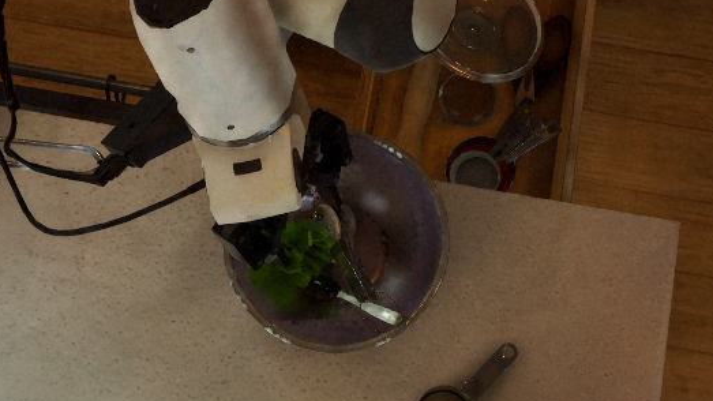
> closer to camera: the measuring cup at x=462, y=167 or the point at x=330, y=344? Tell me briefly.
Going with the point at x=330, y=344.
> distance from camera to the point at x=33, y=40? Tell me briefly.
The camera is 2013 millimeters from the point at x=33, y=40.
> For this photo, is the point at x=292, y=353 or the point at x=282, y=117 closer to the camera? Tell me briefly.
The point at x=282, y=117 is closer to the camera.
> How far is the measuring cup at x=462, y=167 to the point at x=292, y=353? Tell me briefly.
roughly 428 millimeters
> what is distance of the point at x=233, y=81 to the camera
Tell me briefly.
It's about 699 millimeters away.
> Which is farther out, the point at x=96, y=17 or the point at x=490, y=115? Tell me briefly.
It's the point at x=96, y=17.
